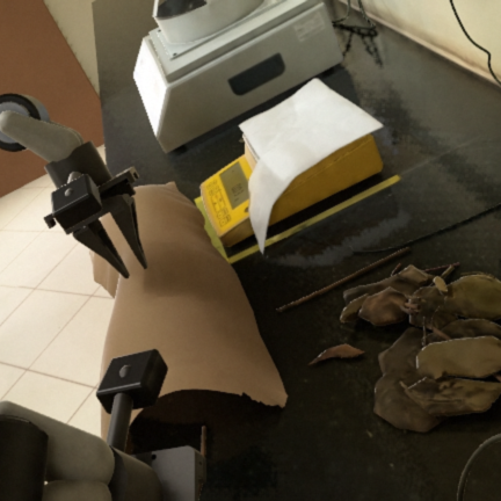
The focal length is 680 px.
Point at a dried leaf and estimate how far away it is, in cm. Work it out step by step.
Location: (433, 299)
Endpoints: (410, 322), (444, 300)
Size in pixels = sqrt((444 - 410)^2 + (322 - 300)^2) = 40 px
Physical size: about 3.6 cm
Distance from the camera = focal length * physical size / size in pixels = 680 * 3.6 / 40 = 61.2 cm
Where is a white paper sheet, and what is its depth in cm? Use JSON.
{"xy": [312, 118], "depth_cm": 87.9}
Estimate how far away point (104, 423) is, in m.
0.687
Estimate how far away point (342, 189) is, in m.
0.844
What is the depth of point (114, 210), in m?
0.689
